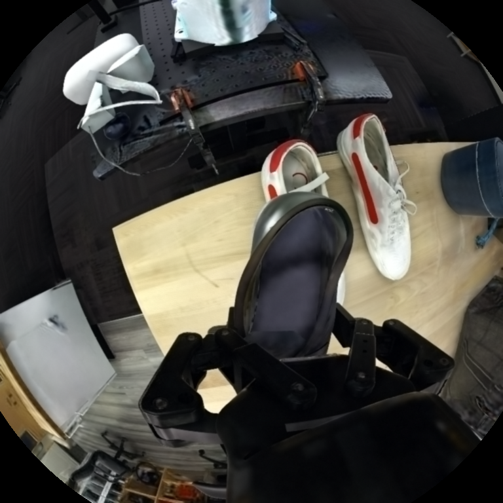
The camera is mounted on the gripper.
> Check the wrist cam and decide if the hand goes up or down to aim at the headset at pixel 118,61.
up
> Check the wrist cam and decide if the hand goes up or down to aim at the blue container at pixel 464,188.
up
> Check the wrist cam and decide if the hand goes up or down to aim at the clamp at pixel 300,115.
up
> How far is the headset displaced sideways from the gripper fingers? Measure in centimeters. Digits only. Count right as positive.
-22.2
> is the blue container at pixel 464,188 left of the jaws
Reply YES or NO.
NO.
